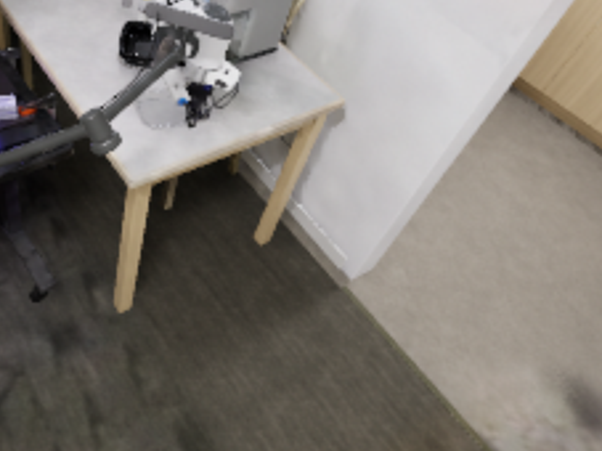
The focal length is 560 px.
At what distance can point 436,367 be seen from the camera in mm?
2210

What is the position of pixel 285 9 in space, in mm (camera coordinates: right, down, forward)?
(-62, -649, 1678)

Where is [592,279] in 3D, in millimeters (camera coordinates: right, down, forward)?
(1137, 205, 2738)

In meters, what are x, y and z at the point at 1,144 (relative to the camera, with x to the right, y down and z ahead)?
(-0.759, -0.205, 1.279)

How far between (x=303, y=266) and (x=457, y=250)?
2.289ft

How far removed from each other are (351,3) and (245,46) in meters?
0.38

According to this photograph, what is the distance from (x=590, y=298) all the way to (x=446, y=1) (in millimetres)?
1564

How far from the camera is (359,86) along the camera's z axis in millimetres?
1917

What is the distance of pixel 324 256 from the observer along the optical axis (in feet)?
7.73

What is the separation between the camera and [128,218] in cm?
151.3

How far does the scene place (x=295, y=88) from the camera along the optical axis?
67.97 inches

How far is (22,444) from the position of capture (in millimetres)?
1551

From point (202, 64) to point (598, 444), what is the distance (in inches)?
73.25

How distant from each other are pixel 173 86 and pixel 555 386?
5.870ft

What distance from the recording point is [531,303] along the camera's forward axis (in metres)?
2.55

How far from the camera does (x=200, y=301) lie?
6.688 feet

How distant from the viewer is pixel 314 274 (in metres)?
2.28
